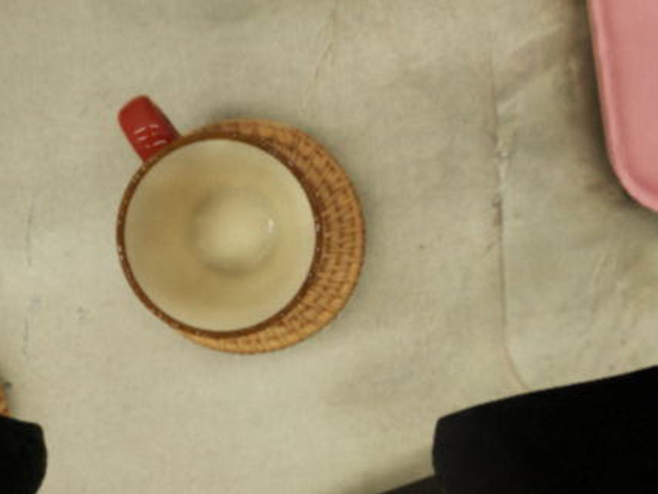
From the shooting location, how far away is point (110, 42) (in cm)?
21.1

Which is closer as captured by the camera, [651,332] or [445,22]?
[445,22]

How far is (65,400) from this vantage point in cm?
22.2

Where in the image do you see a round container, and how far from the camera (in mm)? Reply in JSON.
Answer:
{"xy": [240, 206], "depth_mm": 208}

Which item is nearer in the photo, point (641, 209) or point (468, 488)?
point (468, 488)

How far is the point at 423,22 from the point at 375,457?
0.190 metres

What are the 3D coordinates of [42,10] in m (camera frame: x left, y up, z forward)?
(0.118, 0.097, 0.208)

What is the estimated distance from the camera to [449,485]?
108 mm

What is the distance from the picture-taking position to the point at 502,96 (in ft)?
0.747

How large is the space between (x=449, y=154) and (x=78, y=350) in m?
0.185

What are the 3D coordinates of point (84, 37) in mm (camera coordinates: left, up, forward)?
(101, 86, 210)

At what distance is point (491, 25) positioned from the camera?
225mm

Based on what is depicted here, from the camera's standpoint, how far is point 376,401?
235 mm

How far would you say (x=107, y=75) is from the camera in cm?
21.2

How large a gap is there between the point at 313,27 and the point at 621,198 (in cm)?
14.8

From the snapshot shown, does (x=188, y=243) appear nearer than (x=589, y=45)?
Yes

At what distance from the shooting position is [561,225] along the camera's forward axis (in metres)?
0.235
